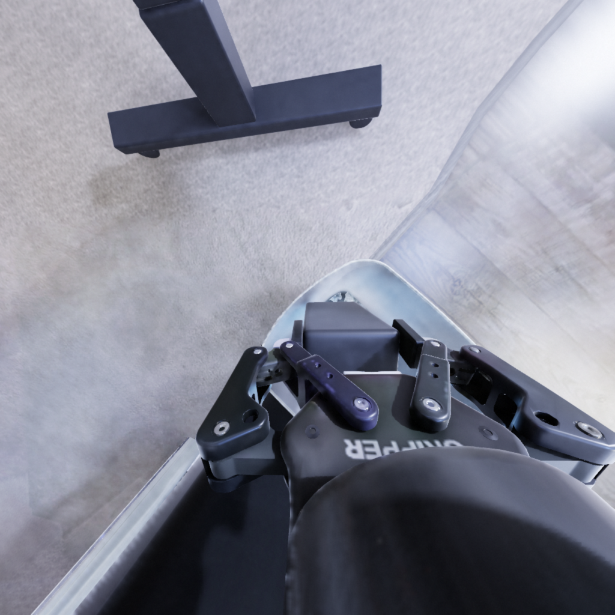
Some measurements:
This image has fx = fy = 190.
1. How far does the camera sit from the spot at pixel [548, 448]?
6.6 cm
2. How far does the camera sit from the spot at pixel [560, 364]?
48.0 cm
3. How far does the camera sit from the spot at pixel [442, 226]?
45.8 cm
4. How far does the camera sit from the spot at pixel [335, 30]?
41.5 cm
